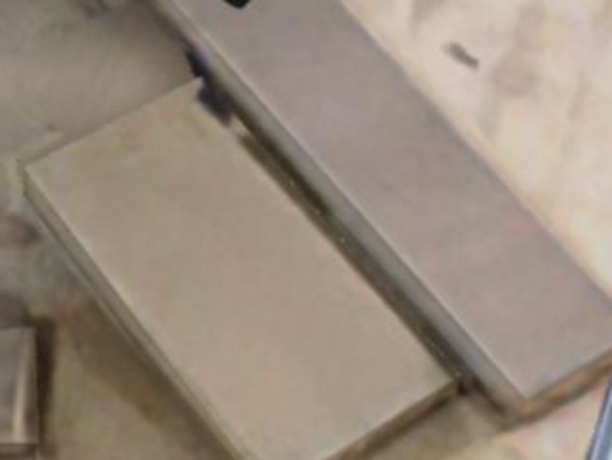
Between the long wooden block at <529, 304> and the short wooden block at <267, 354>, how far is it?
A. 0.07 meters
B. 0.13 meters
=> B
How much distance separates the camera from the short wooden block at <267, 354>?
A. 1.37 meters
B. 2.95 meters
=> A
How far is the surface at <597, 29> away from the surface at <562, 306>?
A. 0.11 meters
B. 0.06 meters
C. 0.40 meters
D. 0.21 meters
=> D
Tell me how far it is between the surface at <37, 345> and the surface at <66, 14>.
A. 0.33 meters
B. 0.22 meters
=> B
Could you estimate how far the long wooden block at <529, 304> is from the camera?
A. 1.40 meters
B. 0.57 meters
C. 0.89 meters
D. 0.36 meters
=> A
